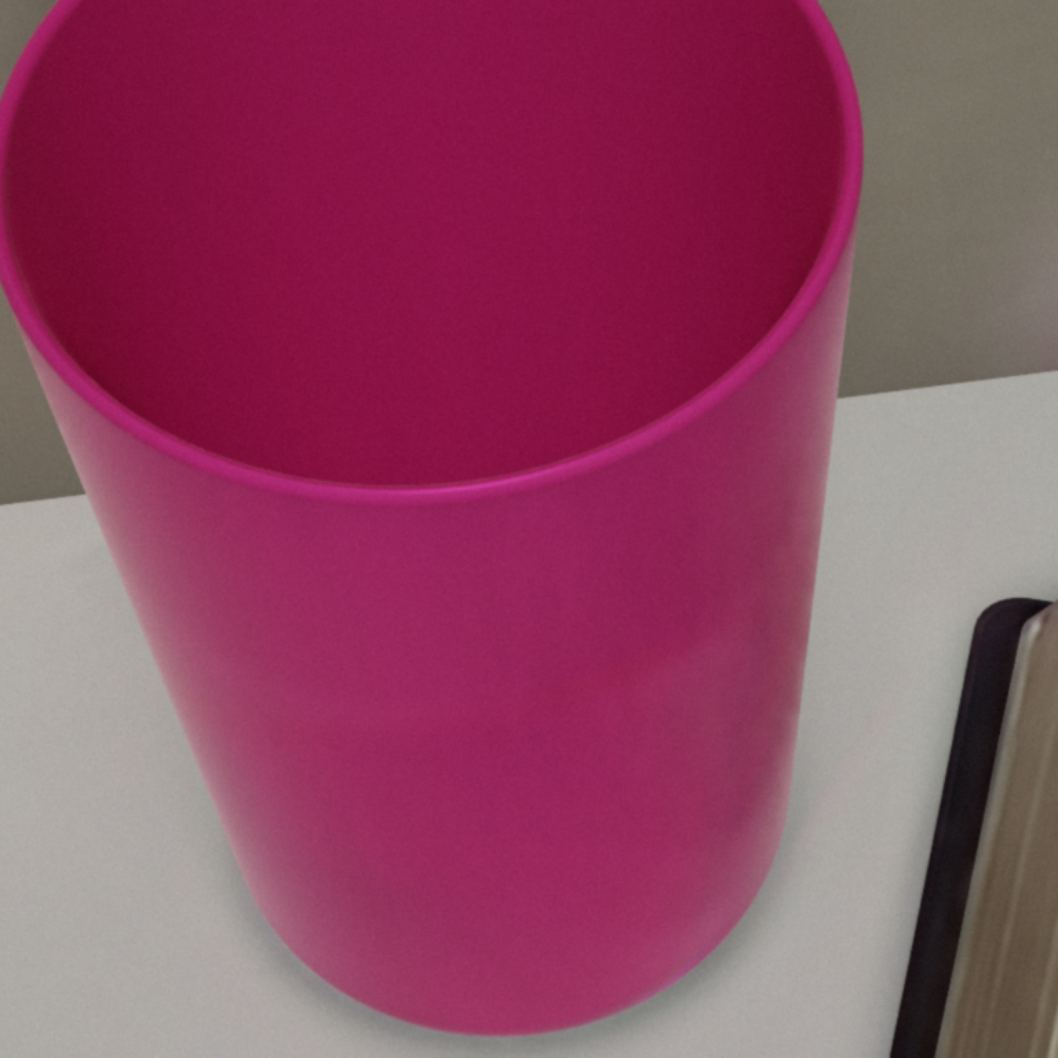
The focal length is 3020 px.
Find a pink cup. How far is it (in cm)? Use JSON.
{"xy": [531, 506], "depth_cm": 27.4}
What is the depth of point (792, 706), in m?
0.359
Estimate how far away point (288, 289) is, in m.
0.363
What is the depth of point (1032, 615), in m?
0.414
